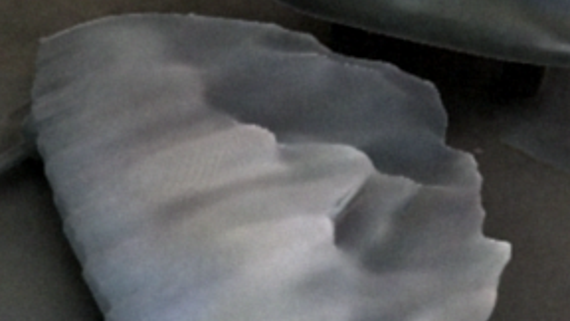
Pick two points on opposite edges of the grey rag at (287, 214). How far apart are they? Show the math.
Physical size ≈ 9.7 cm
Edge pixels: (81, 261), (477, 172)
Size in pixels = √((477 - 81)² + (261 - 172)²) = 406 px
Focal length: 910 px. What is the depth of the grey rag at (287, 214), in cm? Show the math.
Depth = focal length · physical size / size in pixels = 910 · 9.7 / 406 = 21.7 cm
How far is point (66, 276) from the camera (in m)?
0.236
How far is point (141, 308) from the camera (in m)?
0.203
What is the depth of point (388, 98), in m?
0.236
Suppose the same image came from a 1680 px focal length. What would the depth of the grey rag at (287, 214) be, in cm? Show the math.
Depth = focal length · physical size / size in pixels = 1680 · 9.7 / 406 = 40.1 cm
